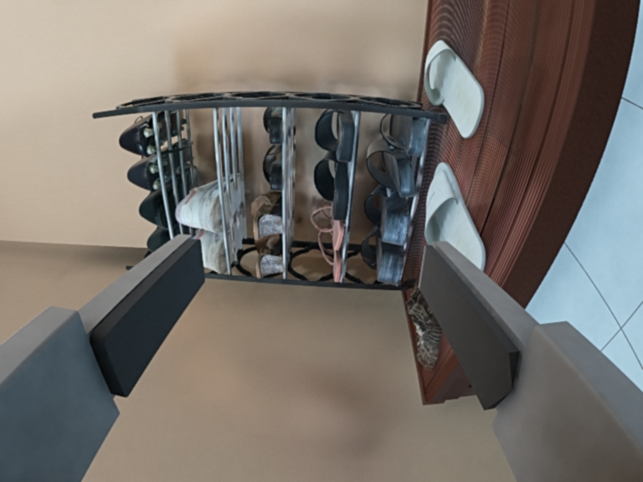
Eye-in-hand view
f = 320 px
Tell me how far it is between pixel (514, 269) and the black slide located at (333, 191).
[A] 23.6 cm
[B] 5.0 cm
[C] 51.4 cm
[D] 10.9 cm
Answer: [C] 51.4 cm
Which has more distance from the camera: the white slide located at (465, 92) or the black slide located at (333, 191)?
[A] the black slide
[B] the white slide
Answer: [A] the black slide
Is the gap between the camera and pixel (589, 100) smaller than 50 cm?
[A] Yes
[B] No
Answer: [A] Yes
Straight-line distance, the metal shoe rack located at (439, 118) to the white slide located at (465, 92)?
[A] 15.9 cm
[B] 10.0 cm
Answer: [B] 10.0 cm
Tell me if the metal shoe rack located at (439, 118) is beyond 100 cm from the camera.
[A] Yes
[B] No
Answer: [B] No
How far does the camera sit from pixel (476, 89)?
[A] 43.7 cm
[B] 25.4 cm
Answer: [A] 43.7 cm
